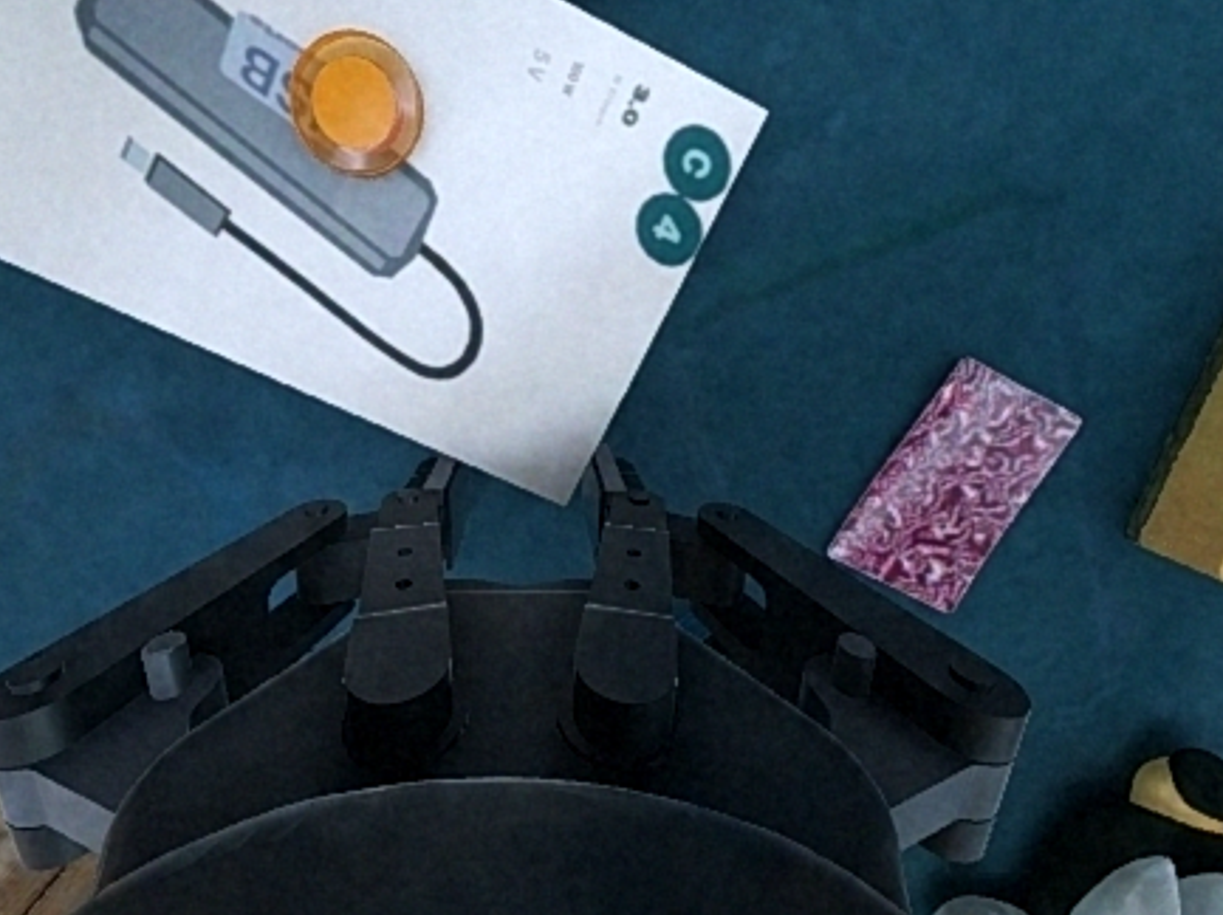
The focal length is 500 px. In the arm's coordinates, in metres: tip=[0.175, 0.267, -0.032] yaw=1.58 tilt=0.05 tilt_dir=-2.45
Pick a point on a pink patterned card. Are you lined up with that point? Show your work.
Pink patterned card: pixel (950, 537)
Spot straight below the gripper: (531, 442)
Offset right in the picture ≈ 0.162 m
Offset up in the picture ≈ -0.034 m
Picture right, in the arm's axes = (cos(yaw), sin(yaw)) = (cos(1.58), sin(1.58)) = (-0.009, 1.000)
Picture up, in the arm's axes = (-sin(yaw), cos(yaw)) = (-1.000, -0.009)
Move = offset right × picture right + offset up × picture up = 0.162 × (-0.009, 1.000) + (-0.034) × (-1.000, -0.009) = (0.033, 0.162) m
New position = tip + move = (0.175, 0.267) + (0.033, 0.162) = (0.208, 0.429) m
Distance to move = √(0.033² + 0.162²) = 0.165 m
Lined up (within 0.02 m)? 0.165 ≥ 0.02, so no
